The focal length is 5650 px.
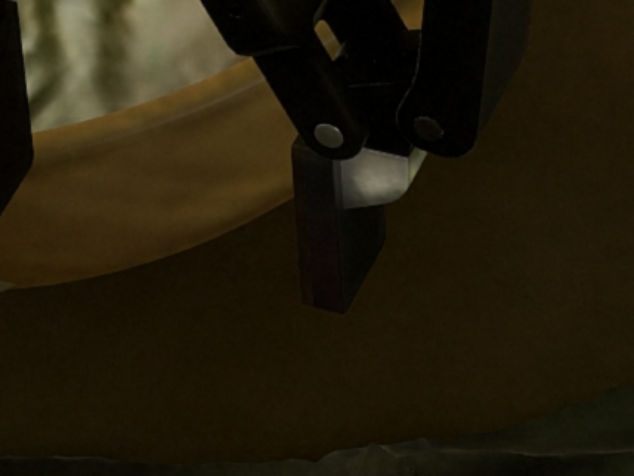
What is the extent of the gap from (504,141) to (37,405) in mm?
131

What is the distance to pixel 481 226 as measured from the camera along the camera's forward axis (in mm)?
1290

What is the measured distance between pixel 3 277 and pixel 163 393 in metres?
0.081

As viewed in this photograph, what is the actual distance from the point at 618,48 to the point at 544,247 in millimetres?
63

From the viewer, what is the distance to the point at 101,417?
1.253m

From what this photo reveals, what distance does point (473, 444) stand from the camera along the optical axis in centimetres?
124.9

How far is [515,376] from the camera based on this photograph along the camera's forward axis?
1264 mm

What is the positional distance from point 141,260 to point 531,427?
0.346ft

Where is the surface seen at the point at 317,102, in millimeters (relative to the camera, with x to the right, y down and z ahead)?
(0, -23, 943)

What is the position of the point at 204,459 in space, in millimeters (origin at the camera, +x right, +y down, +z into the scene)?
(-25, 49, 1247)

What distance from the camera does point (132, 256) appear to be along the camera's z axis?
119.3 centimetres

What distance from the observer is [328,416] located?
4.119 ft

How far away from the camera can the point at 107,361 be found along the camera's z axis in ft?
4.144

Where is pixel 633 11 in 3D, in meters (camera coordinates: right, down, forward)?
(0.075, -0.053, 1.331)

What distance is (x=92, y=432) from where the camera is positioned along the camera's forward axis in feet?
4.104

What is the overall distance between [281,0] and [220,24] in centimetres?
1.1

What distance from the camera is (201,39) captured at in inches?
47.90
